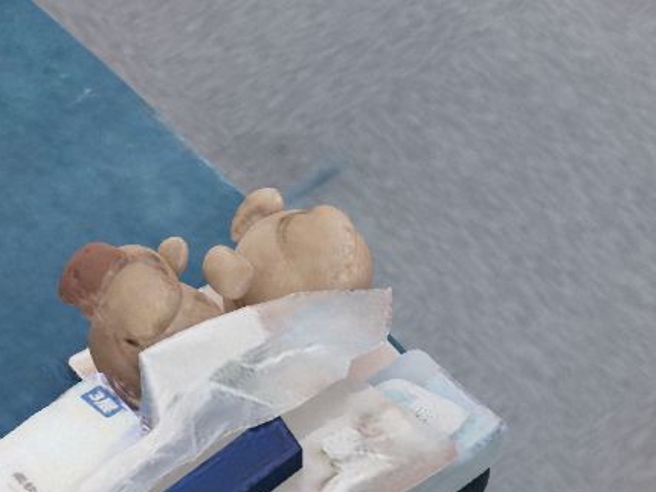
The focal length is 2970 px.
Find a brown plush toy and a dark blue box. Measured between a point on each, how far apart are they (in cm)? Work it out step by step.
Brown plush toy: at (116, 280), depth ≈ 228.5 cm
Dark blue box: at (266, 491), depth ≈ 222.4 cm
Offset in the image plane ≈ 19.6 cm
Depth offset = 228.5 - 222.4 = 6.1 cm
Total distance = √(offset in the image plane² + depth offset²) = √(19.6² + 6.1²) = 20.5 cm
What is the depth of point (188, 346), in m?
2.271
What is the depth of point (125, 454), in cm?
224.0
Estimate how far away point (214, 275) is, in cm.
231.2
